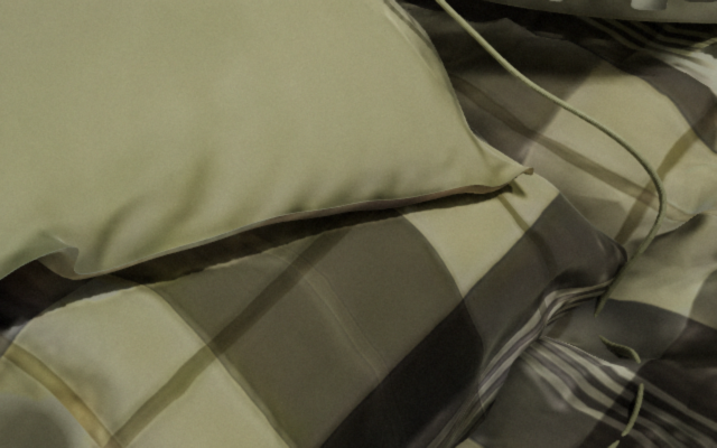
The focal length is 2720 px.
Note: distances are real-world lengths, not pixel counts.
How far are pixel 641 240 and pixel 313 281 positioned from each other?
281 mm

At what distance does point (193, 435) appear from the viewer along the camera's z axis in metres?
1.43

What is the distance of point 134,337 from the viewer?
4.689 ft

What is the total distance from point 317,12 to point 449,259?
15.8cm

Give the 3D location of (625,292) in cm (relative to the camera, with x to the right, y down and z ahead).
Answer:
(16.2, 4.2, 165.3)

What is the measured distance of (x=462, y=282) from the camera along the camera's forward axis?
1.55m

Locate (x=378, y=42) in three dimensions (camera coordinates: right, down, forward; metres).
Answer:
(0.011, -0.104, 1.553)

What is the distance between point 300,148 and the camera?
146.7 cm

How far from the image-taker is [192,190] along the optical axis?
143.1 cm

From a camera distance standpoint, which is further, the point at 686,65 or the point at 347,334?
the point at 686,65

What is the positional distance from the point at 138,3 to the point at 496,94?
1.073ft

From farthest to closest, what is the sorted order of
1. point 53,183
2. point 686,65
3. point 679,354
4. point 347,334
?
point 686,65 > point 679,354 > point 347,334 > point 53,183

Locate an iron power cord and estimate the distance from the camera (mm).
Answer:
[636, 156], 1634 mm

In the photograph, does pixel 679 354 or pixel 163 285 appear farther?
pixel 679 354

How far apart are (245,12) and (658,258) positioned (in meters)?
0.33

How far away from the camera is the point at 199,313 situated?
144.9 centimetres

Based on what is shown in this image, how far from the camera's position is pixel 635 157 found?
1637mm

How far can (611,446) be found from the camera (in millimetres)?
1599
